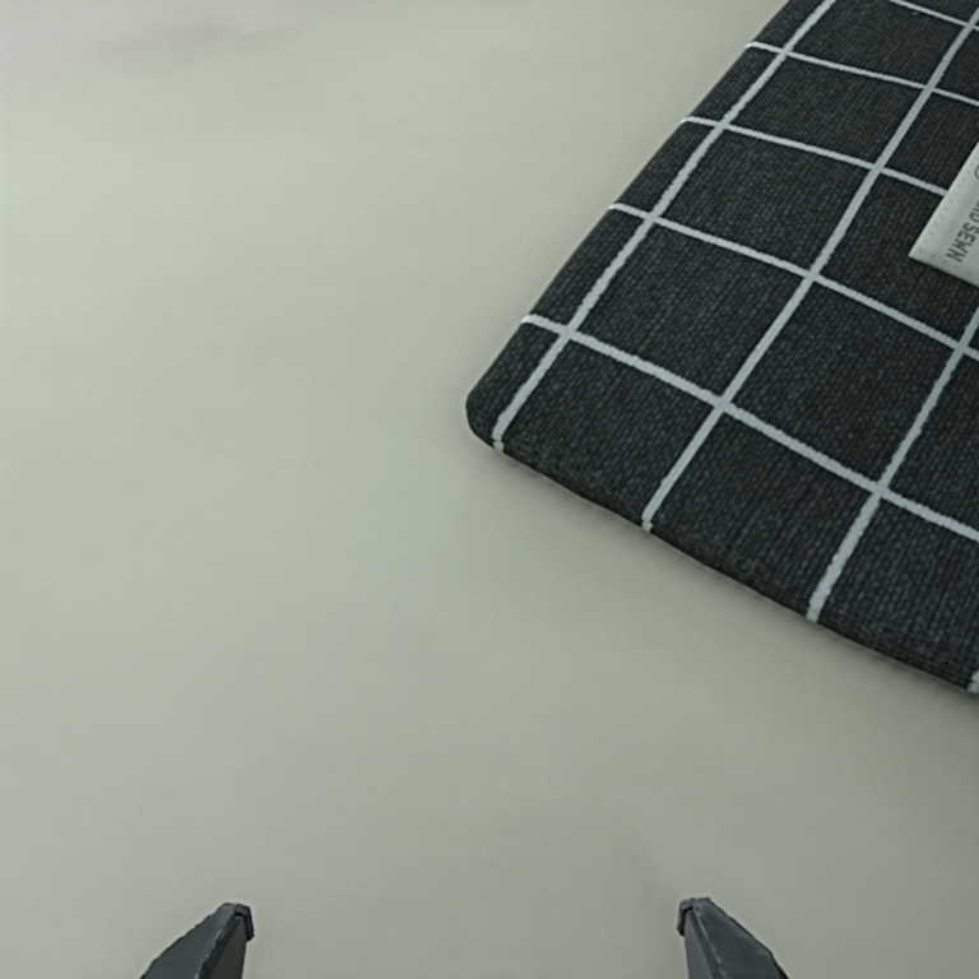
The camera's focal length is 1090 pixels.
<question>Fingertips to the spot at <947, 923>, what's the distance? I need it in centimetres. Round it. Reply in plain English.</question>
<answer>The spot at <947, 923> is located 9 cm from the end effector's fingertips.</answer>
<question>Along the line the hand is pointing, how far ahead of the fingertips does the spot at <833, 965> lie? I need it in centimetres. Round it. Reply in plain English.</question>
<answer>The fingertips would draw even with the spot at <833, 965> after a forward move of 2 cm.</answer>
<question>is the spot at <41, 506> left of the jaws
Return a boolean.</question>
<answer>True</answer>
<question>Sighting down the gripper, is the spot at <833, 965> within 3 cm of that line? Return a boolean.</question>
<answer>False</answer>
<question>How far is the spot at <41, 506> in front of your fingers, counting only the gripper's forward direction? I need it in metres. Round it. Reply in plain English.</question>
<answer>Looking down the gripper's axis, the fingertips are behind the spot at <41, 506> by 0.10 m.</answer>
